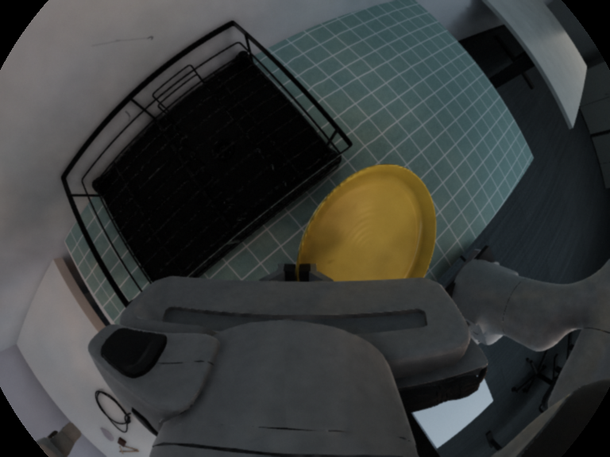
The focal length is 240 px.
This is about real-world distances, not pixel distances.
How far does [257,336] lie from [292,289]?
2.91 inches

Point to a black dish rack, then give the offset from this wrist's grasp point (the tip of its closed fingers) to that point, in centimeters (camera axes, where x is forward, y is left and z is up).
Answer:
(201,156), offset (18.9, 18.4, 16.9)

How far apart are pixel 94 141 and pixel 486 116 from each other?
88.0 centimetres

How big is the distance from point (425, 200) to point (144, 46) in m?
0.433

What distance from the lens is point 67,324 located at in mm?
383

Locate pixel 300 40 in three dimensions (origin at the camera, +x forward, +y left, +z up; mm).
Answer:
(409, 10, 415)

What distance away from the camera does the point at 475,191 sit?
1.470 ft

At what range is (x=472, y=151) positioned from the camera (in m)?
0.445

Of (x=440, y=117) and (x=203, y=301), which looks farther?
(x=440, y=117)

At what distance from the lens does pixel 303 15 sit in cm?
35.6

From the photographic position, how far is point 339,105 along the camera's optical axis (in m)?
0.420

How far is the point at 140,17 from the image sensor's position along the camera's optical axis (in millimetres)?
163

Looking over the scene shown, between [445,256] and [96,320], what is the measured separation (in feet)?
2.840

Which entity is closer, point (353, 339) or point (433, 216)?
point (353, 339)

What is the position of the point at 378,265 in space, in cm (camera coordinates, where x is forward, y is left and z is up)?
(25.6, -8.3, -4.2)

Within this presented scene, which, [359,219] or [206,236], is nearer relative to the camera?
[359,219]

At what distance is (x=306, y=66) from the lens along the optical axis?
0.412 meters

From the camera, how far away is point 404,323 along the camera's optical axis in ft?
0.358
